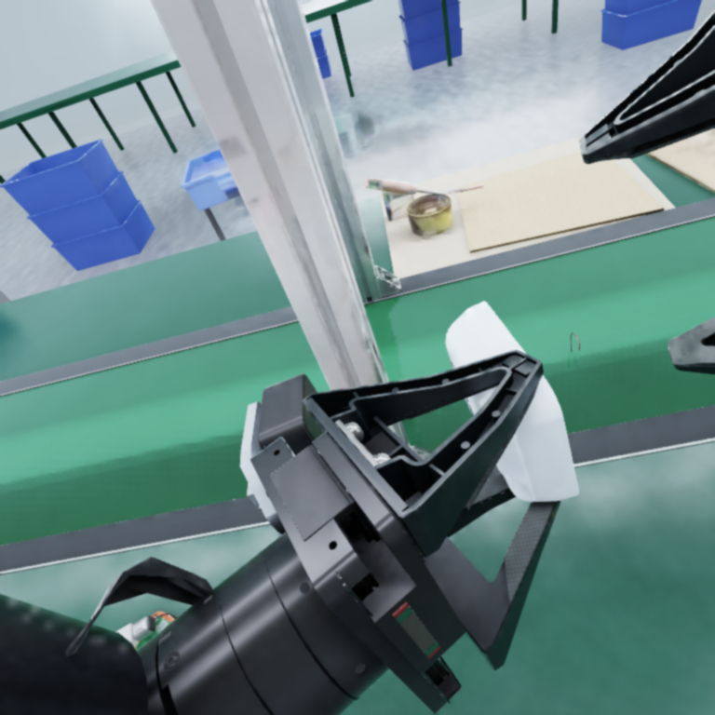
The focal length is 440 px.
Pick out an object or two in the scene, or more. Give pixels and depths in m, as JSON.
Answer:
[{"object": "cardboard", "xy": [518, 200], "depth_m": 0.809}, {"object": "white housing", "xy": [538, 438], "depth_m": 0.156}, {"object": "metal frame pillar", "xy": [254, 119], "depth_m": 0.215}]

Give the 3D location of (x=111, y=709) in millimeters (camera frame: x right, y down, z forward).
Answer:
(-58, 83, 104)

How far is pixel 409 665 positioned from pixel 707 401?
1.538 feet

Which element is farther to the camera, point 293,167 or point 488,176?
point 488,176

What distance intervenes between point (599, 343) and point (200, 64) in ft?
1.70

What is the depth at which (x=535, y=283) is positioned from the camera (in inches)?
25.41

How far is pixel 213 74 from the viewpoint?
19.1 centimetres

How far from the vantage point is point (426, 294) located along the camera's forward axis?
0.69m

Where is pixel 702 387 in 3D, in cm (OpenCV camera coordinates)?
(36.5, 3.2, 46.3)

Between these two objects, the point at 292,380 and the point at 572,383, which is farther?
the point at 572,383

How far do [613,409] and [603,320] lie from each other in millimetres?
142

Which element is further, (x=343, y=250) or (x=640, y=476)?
(x=640, y=476)

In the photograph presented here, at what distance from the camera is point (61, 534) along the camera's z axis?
54.4cm

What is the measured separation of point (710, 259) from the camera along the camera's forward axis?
1.930ft

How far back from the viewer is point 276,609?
0.13 m

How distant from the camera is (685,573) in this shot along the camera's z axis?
1.150 feet

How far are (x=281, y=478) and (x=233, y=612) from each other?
0.04 metres

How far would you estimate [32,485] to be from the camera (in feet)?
2.05
